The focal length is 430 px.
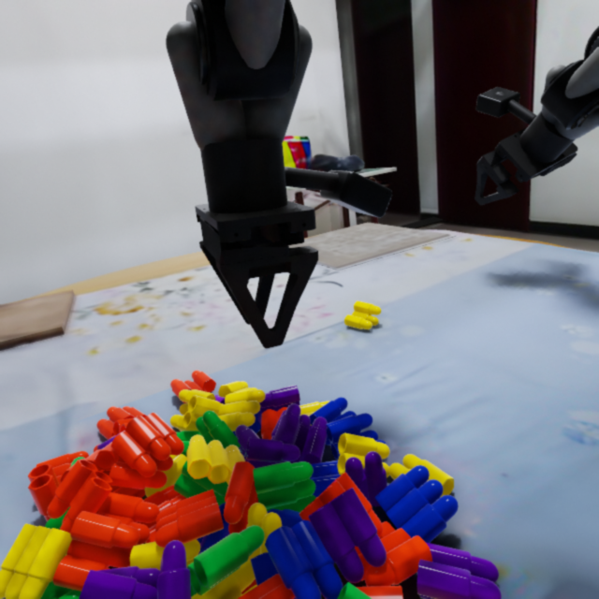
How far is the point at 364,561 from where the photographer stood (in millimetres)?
233

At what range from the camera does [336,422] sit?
1.113 feet

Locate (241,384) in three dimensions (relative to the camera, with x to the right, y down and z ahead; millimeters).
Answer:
(-58, 85, 430)

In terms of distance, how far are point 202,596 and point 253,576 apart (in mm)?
28

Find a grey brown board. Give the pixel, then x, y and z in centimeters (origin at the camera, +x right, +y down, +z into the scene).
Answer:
(343,250), at (9.7, -10.7, 93.9)

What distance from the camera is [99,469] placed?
30.9cm

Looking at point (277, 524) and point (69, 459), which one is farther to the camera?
point (69, 459)

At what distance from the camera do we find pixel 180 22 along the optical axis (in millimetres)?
235

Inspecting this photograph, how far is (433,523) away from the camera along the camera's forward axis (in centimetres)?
25.2

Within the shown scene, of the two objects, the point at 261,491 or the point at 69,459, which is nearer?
the point at 261,491

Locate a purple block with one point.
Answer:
[338, 522]

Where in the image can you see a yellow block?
(197,455)

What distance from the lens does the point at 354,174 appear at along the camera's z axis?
31.4cm

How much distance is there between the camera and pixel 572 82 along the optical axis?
0.466 metres

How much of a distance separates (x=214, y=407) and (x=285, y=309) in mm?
131

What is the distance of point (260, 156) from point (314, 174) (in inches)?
2.14

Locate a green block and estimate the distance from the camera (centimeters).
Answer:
[235,548], 22.1 centimeters

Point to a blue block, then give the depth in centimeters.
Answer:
[308,577], 20.7 centimeters

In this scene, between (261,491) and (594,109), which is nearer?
(261,491)

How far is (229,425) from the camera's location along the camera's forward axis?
0.362 meters

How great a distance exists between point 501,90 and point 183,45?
21.17 inches

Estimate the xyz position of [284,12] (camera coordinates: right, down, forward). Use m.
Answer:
(-0.008, -0.155, 0.233)
